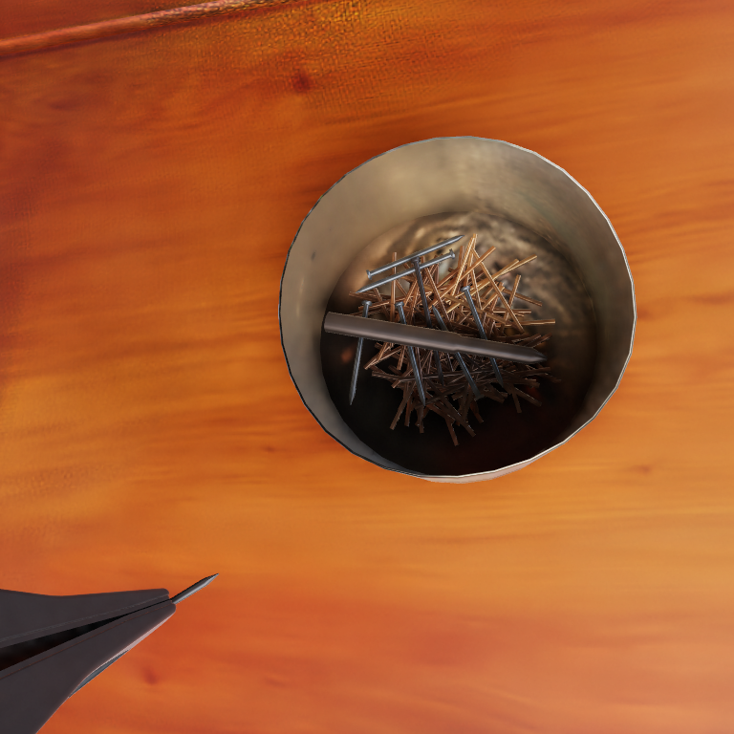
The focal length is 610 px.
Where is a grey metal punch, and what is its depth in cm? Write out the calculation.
Location: (446, 341)
Edge pixels: (325, 321), (547, 358)
Apparent size = √((547 − 325)² + (358 − 321)²) = 225 px
Real size ≈ 8.0 cm
Depth = focal length × real size ÷ apparent size = 610 × 8.0 ÷ 225 = 21.7 cm
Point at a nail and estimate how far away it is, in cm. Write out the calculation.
Location: (390, 265)
Edge pixels: (367, 275), (458, 240)
Apparent size = √((458 − 367)² + (275 − 240)²) = 97 px
Real size ≈ 3.7 cm
Depth = focal length × real size ÷ apparent size = 610 × 3.7 ÷ 97 = 23.3 cm
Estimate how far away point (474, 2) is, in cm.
26.3
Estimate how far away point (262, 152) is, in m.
0.27
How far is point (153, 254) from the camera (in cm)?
26.5
